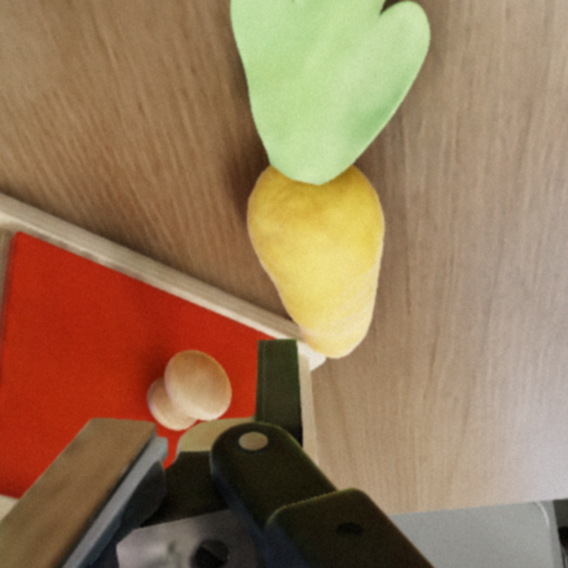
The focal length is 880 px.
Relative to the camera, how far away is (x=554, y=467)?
0.459 metres

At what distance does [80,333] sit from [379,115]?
11.2cm

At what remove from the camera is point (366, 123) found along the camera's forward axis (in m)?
0.232

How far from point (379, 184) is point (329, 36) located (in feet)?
0.218

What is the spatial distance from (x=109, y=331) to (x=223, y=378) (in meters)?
0.040

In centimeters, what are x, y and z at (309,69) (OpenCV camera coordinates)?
(0.7, -5.5, 23.2)

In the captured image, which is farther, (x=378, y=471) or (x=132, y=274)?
(x=378, y=471)

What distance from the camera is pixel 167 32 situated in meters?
0.235

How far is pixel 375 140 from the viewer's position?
268 mm

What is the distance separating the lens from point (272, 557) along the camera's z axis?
0.330ft

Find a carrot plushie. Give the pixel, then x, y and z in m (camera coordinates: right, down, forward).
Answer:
(324,123), at (0.010, -0.042, 0.236)

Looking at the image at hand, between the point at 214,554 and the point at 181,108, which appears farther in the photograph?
the point at 181,108

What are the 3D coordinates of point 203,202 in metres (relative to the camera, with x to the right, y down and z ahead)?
(-0.026, -0.026, 0.286)

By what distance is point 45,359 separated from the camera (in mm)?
256

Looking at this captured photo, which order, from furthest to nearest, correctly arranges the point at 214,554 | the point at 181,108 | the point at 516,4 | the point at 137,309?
the point at 137,309
the point at 181,108
the point at 516,4
the point at 214,554

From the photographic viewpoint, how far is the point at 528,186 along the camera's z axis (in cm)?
28.8

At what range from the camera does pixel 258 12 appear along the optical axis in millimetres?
227

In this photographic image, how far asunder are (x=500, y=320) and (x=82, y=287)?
16.5cm
